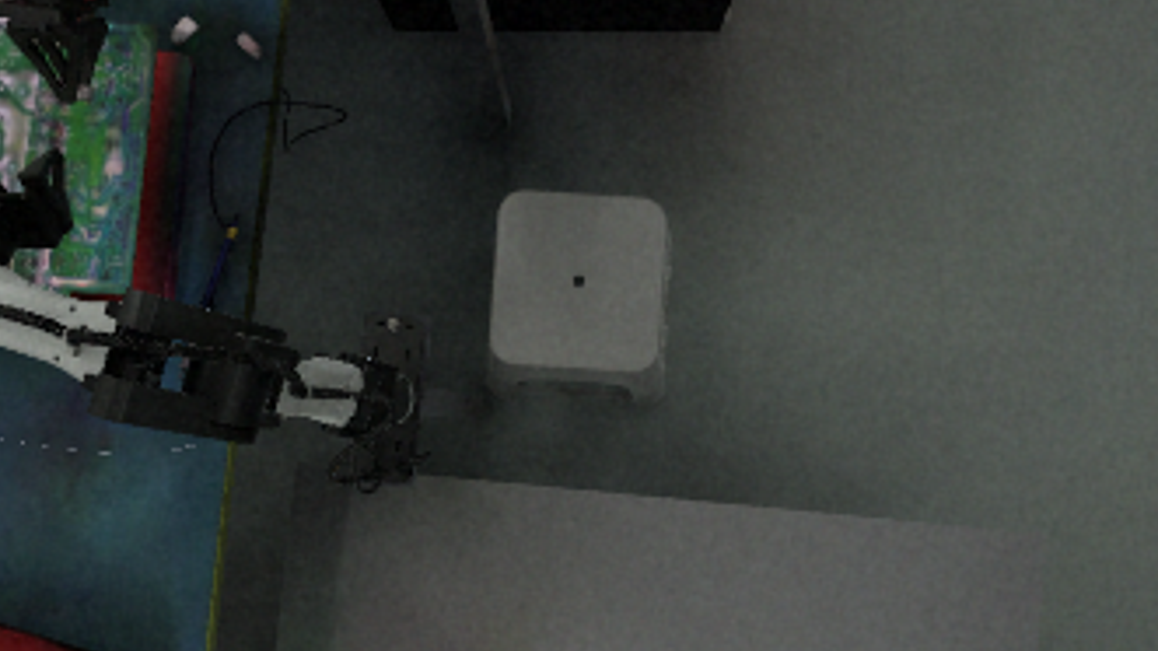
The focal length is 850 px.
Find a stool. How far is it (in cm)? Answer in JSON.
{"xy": [599, 232], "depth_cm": 136.1}
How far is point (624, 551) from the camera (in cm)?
129.3
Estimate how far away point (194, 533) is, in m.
1.029
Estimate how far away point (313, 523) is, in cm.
129.3
